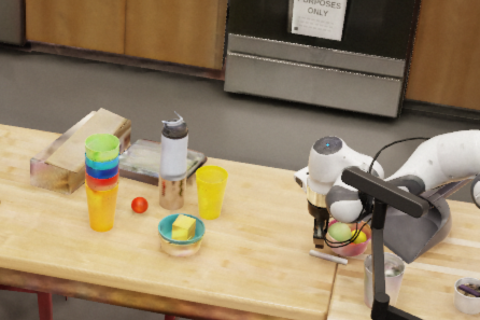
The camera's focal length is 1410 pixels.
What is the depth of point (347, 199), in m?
3.229
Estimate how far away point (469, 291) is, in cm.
344.0
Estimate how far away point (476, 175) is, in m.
3.091
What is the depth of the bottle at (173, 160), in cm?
365.6
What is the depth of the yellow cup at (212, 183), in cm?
376.0
